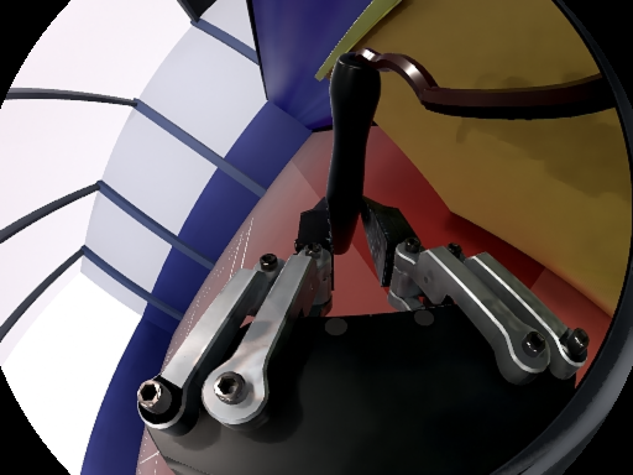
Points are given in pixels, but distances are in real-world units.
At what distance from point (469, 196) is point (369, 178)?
1.153 m

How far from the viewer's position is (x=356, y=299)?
3.557 feet

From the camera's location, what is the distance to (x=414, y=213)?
1.086 meters

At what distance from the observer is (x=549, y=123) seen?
0.167m

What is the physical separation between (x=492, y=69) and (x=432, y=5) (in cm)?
11.1

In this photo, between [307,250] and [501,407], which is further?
[307,250]

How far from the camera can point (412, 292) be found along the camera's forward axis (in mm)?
71

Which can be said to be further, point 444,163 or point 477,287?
point 444,163

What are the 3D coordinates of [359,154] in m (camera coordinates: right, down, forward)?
(0.016, -0.031, 0.082)

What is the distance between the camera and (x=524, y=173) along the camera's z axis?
0.296m

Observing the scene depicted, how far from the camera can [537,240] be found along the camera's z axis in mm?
410

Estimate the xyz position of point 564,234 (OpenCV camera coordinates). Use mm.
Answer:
(502, -6, 285)

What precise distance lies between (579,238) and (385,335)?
522 mm

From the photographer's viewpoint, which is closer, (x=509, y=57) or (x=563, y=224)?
(x=509, y=57)

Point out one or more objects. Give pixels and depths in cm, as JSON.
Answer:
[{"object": "black handle", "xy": [354, 103], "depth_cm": 5.8}, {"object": "dark brown jump rope", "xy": [508, 104], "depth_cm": 1.9}]

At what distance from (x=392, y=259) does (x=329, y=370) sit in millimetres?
50

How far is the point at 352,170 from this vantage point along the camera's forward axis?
3.51 inches

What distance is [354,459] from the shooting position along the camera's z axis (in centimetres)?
2.3
